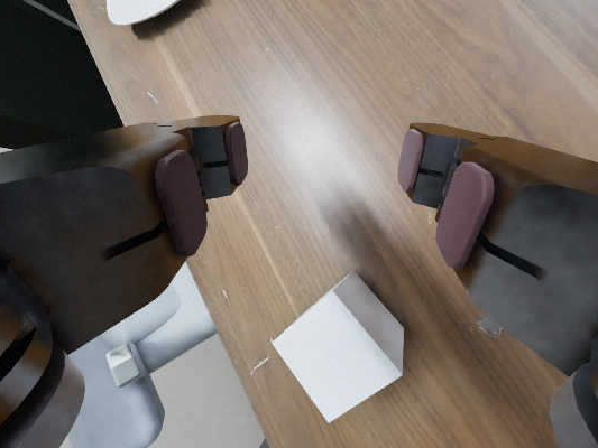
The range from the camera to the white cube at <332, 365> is 0.16 meters.
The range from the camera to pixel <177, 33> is 0.30 meters.
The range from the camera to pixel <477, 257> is 0.06 meters.
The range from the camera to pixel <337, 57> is 0.22 meters.
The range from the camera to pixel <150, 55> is 0.33 meters.
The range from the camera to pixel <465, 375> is 0.18 meters.
